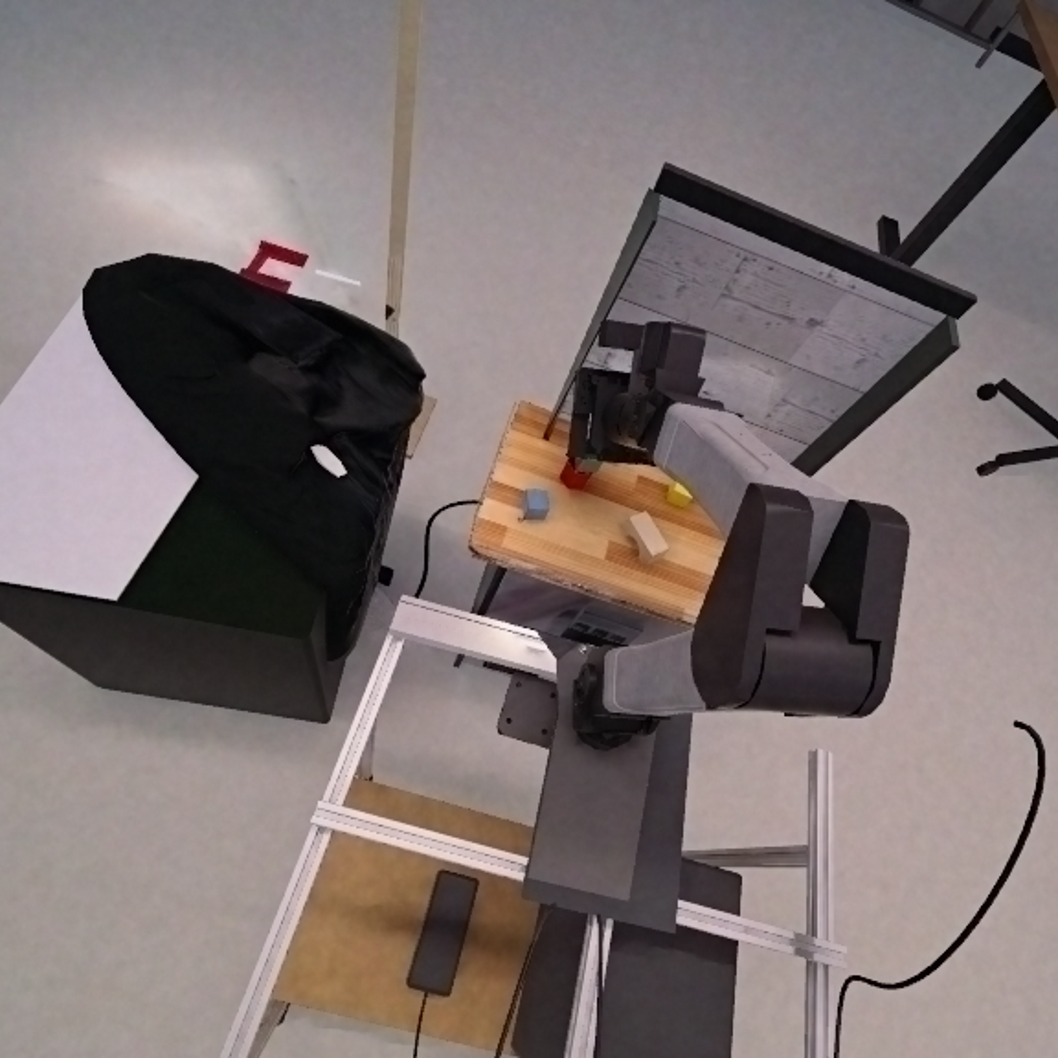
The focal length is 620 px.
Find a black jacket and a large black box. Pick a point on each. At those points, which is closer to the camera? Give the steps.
Black jacket: at (316, 395), depth ≈ 78.9 cm
Large black box: at (171, 574), depth ≈ 69.8 cm
Compare the depths: 69.8 < 78.9
Closer: large black box
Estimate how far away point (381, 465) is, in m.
0.789
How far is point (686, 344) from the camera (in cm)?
56.7
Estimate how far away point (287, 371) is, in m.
0.809
